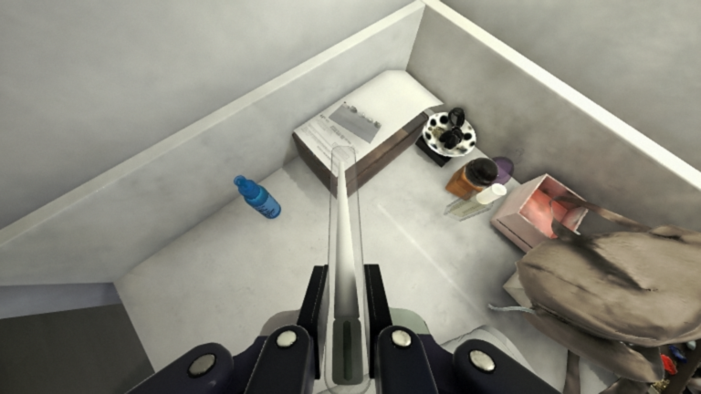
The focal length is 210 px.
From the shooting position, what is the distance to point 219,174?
0.303 meters

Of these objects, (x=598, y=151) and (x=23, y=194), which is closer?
(x=23, y=194)

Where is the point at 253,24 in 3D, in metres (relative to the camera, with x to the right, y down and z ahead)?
(-0.096, -0.171, 0.210)

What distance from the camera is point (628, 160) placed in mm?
266

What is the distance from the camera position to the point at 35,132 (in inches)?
6.50

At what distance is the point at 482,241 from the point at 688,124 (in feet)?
0.809

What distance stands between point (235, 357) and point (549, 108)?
1.383 ft

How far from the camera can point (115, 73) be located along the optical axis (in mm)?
171

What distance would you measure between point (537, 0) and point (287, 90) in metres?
0.324

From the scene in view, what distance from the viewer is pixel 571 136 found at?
294mm

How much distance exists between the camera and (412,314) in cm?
7.2

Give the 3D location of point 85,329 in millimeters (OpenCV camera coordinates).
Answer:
(-1345, 674, 1076)

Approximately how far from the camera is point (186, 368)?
4.9cm

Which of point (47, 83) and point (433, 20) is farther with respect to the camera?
point (433, 20)

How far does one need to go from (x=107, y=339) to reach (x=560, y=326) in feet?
5.806

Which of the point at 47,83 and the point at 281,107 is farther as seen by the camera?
the point at 281,107

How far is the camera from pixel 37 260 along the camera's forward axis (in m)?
0.221

